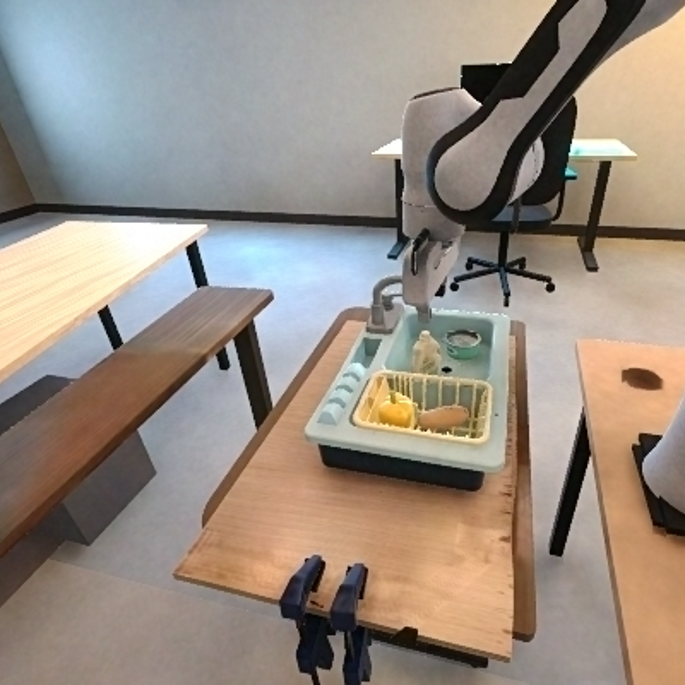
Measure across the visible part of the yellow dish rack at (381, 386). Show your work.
True size ≈ 18.2 cm
Edges: (360, 400), (489, 414)
Size in pixels = √((489 − 360)² + (414 − 400)²) = 130 px
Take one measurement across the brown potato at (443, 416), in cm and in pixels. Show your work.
True size ≈ 7.4 cm
Edges: (418, 419), (468, 415)
Size in pixels = √((468 − 418)² + (419 − 415)²) = 50 px
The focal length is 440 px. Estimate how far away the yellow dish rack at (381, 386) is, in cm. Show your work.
Distance = focal length × true size ÷ size in pixels = 440 × 18.2 ÷ 130 = 61.6 cm
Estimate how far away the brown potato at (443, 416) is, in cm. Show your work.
Distance = focal length × true size ÷ size in pixels = 440 × 7.4 ÷ 50 = 65.1 cm
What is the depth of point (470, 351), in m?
0.807
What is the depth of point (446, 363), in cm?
81.5
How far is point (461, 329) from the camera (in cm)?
85.1
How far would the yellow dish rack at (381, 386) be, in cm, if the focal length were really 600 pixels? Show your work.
Distance = focal length × true size ÷ size in pixels = 600 × 18.2 ÷ 130 = 84.0 cm
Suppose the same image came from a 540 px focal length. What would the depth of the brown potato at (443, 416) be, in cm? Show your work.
Distance = focal length × true size ÷ size in pixels = 540 × 7.4 ÷ 50 = 79.9 cm
